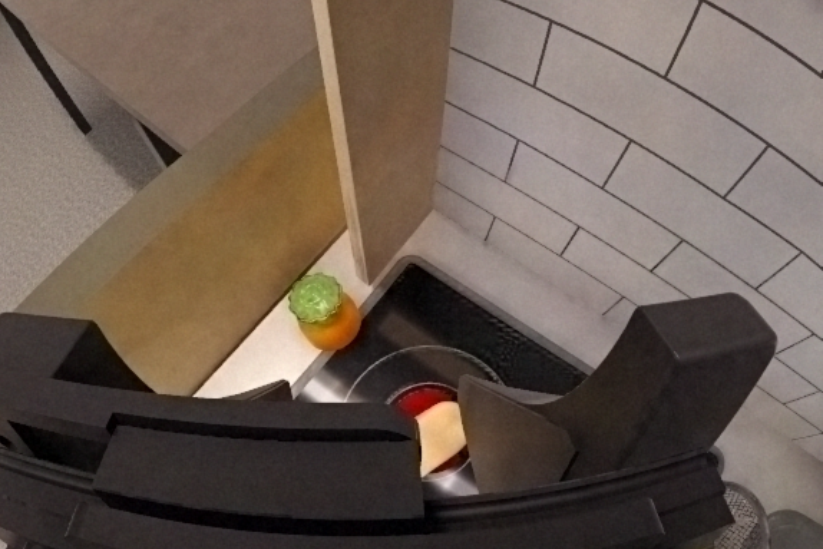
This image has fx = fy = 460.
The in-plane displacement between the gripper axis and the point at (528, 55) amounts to 7 centimetres to the right and 10 centimetres up.
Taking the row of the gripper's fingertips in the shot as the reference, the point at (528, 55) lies above it.
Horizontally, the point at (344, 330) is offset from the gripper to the left.
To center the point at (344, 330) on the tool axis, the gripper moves 2 centimetres to the left and 6 centimetres down.
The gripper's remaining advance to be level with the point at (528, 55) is 9 centimetres.
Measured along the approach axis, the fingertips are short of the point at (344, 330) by 9 centimetres.
